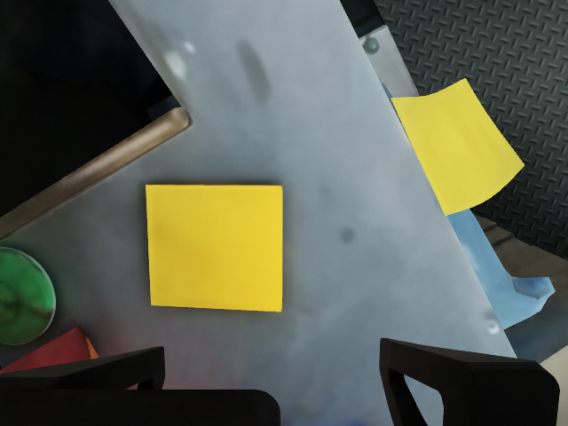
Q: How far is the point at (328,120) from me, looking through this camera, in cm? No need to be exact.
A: 24
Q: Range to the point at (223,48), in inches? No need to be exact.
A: 9
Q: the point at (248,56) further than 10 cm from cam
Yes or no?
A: Yes.
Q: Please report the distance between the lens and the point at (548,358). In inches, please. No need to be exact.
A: 12
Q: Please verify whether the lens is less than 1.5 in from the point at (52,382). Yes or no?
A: No.
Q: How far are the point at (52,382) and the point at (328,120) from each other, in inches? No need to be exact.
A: 7
